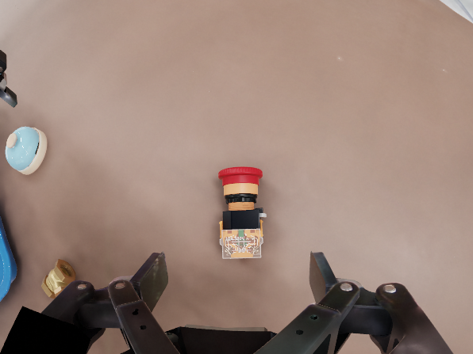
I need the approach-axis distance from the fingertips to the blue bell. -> 81mm.
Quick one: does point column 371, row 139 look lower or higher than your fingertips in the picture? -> Higher.
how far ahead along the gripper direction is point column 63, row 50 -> 199mm.
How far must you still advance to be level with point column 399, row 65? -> 160mm.
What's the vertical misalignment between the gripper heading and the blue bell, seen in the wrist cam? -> Up: 75mm.
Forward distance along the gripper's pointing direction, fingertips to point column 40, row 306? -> 35mm.
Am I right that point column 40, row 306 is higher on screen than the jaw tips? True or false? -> False.
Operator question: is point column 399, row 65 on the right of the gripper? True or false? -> True.
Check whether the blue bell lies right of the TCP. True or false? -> False.
